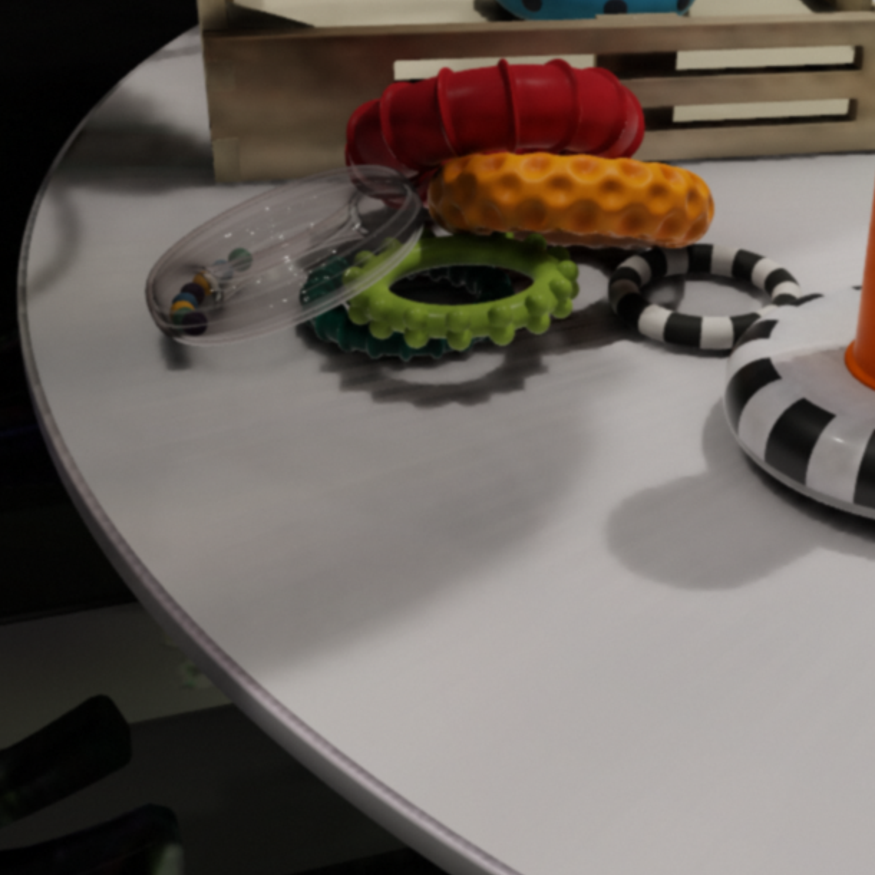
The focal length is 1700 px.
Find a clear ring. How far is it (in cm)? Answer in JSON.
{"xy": [227, 300], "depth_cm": 45.6}
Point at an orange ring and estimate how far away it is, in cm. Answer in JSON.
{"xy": [650, 190], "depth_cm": 49.3}
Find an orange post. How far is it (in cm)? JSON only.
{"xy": [838, 415], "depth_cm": 42.7}
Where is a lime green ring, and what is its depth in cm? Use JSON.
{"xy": [418, 326], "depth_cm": 46.5}
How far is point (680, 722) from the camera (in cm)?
36.4
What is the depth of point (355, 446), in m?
0.451
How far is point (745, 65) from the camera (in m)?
0.725
